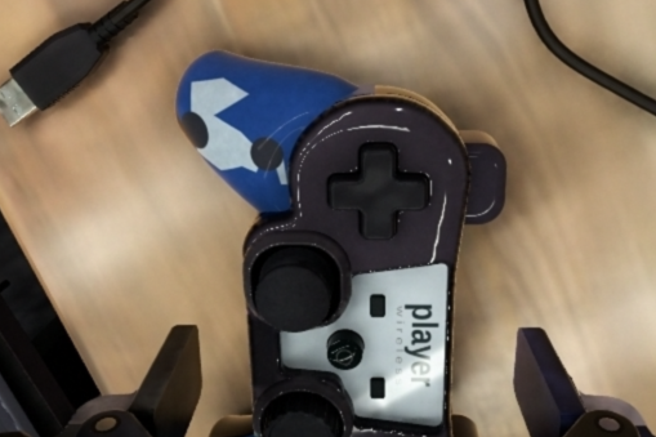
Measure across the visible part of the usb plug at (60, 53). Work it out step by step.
True span: about 1.6 cm
Edge pixels: (48, 37), (83, 81)
Apparent span = sqrt((83 - 48)^2 + (81 - 37)^2) = 56 px
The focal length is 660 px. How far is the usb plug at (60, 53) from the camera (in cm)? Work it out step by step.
Distance from the camera = focal length * true span / apparent span = 660 * 1.6 / 56 = 18.9 cm
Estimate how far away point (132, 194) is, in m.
0.22
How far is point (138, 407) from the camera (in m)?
0.14
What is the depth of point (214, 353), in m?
0.24
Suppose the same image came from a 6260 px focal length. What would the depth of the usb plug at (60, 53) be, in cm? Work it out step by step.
Distance from the camera = focal length * true span / apparent span = 6260 * 1.6 / 56 = 178.9 cm
